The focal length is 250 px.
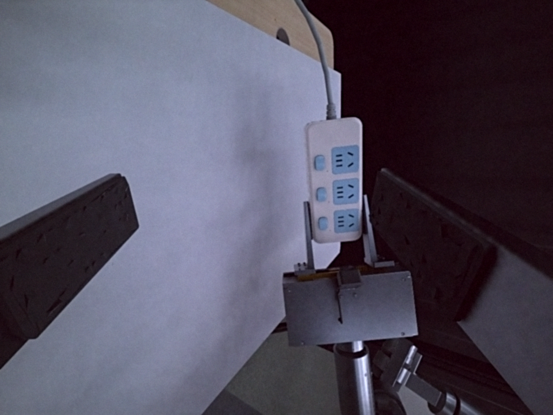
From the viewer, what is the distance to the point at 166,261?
0.258 m

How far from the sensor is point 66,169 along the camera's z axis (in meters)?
0.181

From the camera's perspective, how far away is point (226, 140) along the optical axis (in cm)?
31.3

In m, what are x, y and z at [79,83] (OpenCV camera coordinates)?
(-0.147, -0.092, 0.183)

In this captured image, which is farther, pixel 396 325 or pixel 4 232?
pixel 396 325

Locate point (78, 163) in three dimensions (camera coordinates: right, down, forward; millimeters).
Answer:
(-151, -34, 187)

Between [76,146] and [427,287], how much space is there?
236 mm

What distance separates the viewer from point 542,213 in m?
1.207

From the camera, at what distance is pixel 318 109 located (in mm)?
532

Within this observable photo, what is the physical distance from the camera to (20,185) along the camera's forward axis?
0.531 feet

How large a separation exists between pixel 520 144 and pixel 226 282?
155.9 cm

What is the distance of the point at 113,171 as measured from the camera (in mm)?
208

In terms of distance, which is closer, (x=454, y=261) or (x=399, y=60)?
(x=454, y=261)

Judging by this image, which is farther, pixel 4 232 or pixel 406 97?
pixel 406 97

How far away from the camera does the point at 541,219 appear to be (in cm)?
121.2

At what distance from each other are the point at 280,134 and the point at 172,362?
352mm

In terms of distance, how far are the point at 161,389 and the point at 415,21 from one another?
1.754 metres
